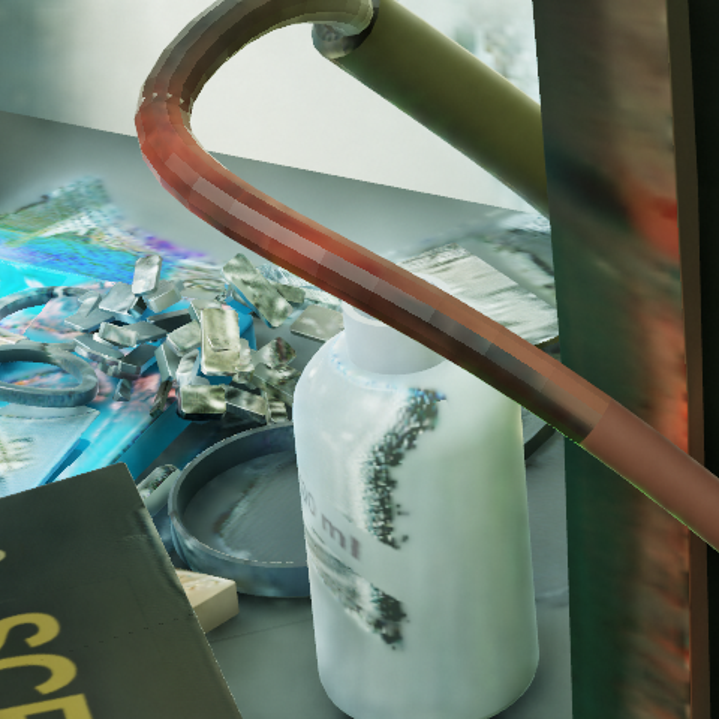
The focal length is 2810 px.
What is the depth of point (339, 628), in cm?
47.3
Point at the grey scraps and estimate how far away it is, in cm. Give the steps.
Location: (114, 339)
Edge pixels: (100, 370), (156, 326)
Size in the image = sqrt((156 - 100)^2 + (370 - 326)^2) = 71 px
True size: about 1.5 cm
Distance = focal length * true size / size in the image = 2810 * 1.5 / 71 = 59.4 cm
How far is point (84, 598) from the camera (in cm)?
45.9
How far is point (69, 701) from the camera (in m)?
0.436
